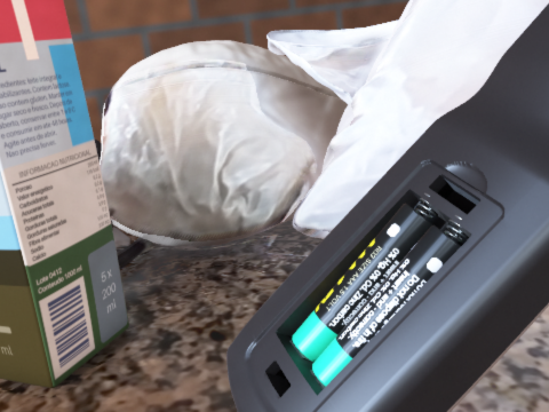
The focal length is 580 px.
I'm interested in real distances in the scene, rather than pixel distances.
The distance separating pixel (453, 60) and pixel (468, 92) is roughly two centimetres.
Comparing how far pixel (453, 60) and pixel (524, 271) are from the camera, the nearer is pixel (524, 271).
The camera's distance to pixel (487, 330) comes out to twelve centimetres.
